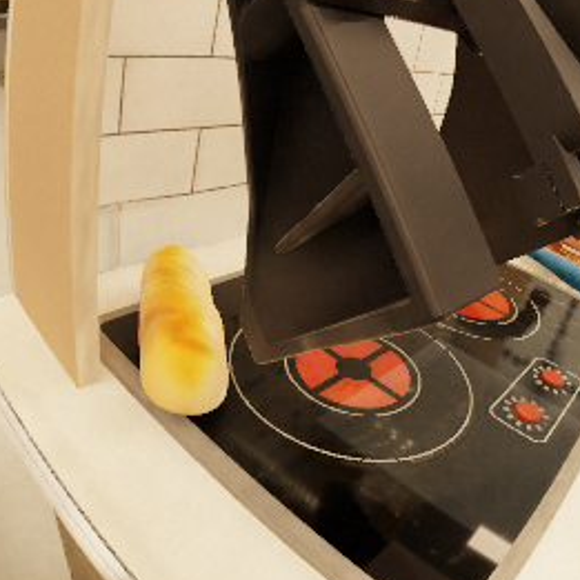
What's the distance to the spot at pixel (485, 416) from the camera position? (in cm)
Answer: 22.0
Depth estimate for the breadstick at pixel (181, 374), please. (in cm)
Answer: 18.2
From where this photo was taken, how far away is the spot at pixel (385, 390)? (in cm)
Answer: 22.6
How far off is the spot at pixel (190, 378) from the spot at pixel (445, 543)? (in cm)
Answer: 10.1
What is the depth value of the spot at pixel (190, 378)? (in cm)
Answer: 18.3
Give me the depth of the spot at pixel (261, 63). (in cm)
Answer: 10.2
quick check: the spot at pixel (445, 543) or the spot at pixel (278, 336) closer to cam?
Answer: spot at pixel (278, 336)
